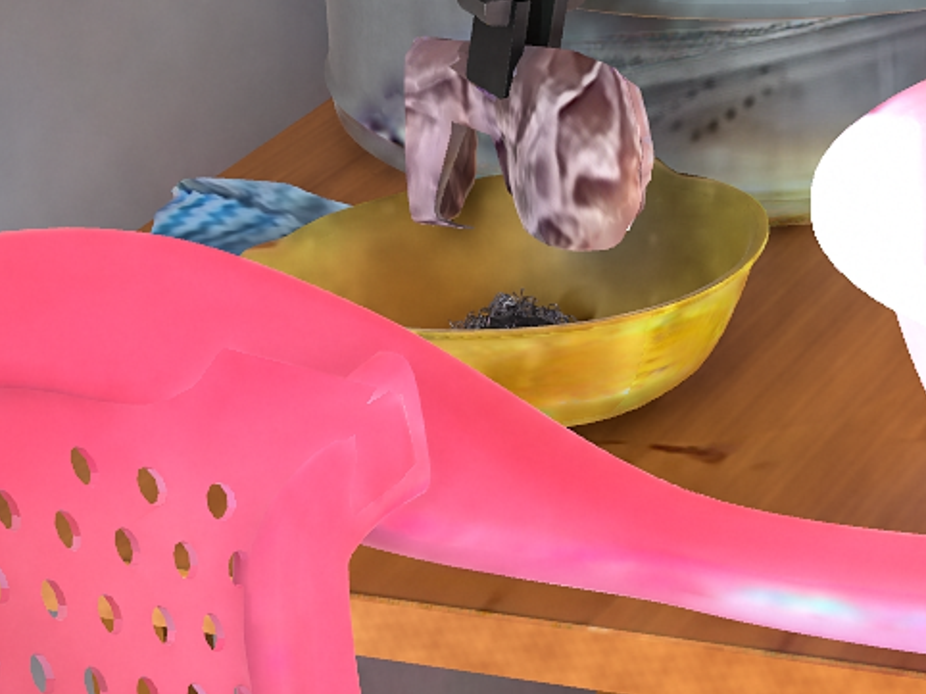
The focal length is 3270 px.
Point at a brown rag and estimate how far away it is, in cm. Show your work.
Pixel: (586, 152)
Opposite edges: (519, 217), (535, 46)
Size in the image = √((535 - 519)² + (217 - 46)²) = 172 px
Real size ≈ 6.1 cm
Distance = focal length · real size / size in the image = 3270 · 6.1 / 172 = 116.0 cm
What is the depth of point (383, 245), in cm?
125.8
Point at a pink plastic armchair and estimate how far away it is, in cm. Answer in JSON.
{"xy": [425, 466], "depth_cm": 85.5}
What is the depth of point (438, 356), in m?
0.884
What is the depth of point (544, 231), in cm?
114.2
